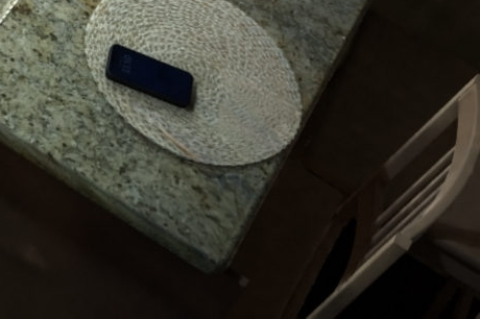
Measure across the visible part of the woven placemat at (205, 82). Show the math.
Physical size ≈ 37.8 cm
Endpoints: (95, 9), (292, 140)
Apparent size = √((292 − 95)² + (140 − 9)²) = 237 px
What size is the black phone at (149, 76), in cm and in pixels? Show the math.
Physical size ≈ 14.6 cm
Endpoints: (107, 59), (191, 93)
Apparent size = √((191 − 107)² + (93 − 59)²) = 91 px
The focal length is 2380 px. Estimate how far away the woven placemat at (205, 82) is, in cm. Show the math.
Depth = focal length × physical size / apparent size = 2380 × 37.8 / 237 = 379.6 cm
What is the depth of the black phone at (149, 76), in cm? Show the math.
Depth = focal length × physical size / apparent size = 2380 × 14.6 / 91 = 381.8 cm
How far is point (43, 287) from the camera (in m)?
3.781
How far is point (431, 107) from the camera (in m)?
4.475
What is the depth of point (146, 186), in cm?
361.3
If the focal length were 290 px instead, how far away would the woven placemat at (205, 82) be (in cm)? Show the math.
Depth = focal length × physical size / apparent size = 290 × 37.8 / 237 = 46.3 cm
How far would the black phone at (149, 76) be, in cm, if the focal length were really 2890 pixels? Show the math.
Depth = focal length × physical size / apparent size = 2890 × 14.6 / 91 = 463.7 cm
